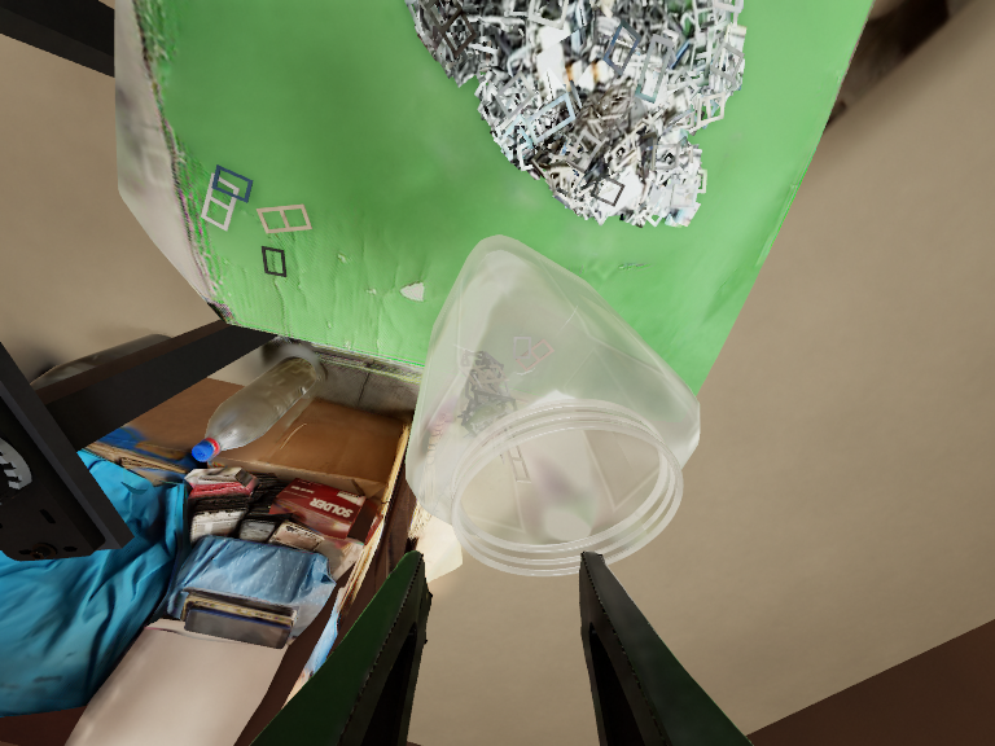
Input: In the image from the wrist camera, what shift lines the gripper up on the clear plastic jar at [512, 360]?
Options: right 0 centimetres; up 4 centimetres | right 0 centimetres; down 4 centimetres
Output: right 0 centimetres; up 4 centimetres
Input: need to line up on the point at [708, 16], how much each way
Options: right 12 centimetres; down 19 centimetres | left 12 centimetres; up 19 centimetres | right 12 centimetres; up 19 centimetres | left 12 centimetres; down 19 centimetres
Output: right 12 centimetres; up 19 centimetres
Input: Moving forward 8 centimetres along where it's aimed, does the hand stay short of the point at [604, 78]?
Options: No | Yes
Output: Yes
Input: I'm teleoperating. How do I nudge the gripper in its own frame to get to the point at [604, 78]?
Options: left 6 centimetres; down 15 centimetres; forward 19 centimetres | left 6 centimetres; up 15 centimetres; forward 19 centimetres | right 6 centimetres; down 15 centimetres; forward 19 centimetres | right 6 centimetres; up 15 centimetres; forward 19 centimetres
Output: right 6 centimetres; up 15 centimetres; forward 19 centimetres
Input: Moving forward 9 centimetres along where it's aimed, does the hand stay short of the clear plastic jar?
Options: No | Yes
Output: No
